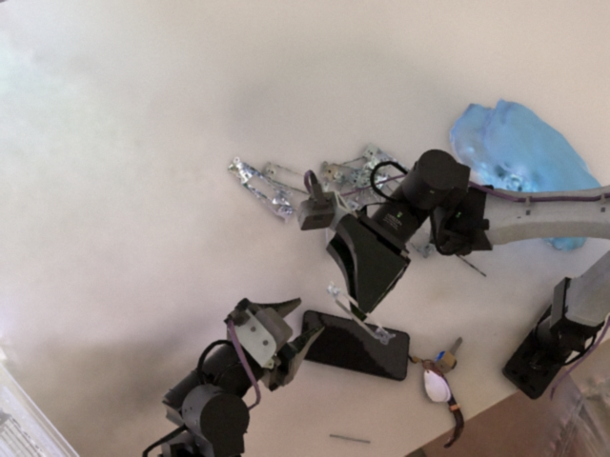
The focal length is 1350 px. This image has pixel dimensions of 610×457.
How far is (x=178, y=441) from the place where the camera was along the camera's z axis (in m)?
1.497

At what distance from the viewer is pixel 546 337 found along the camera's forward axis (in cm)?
200.9

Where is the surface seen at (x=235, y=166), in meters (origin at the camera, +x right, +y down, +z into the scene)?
(-0.104, -0.094, 2.027)

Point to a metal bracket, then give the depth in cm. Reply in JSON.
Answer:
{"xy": [349, 312], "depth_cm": 168.4}

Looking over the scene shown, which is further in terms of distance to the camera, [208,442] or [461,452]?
[461,452]

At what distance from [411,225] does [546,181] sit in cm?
47.7

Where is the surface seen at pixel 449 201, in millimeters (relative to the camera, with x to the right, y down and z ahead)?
(183, -35, 1710)

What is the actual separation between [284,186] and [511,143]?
37.9 centimetres

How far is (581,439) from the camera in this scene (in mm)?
2262

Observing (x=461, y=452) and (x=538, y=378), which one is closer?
(x=538, y=378)

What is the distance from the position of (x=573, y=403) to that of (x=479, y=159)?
0.451m

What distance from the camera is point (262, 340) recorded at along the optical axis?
1445 mm

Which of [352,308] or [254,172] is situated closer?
[352,308]

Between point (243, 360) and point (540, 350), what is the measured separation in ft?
2.453

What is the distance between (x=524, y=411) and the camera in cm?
237.5

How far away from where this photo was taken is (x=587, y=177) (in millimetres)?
2169

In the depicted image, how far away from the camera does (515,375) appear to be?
6.578 feet

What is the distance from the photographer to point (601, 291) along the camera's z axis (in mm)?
1834
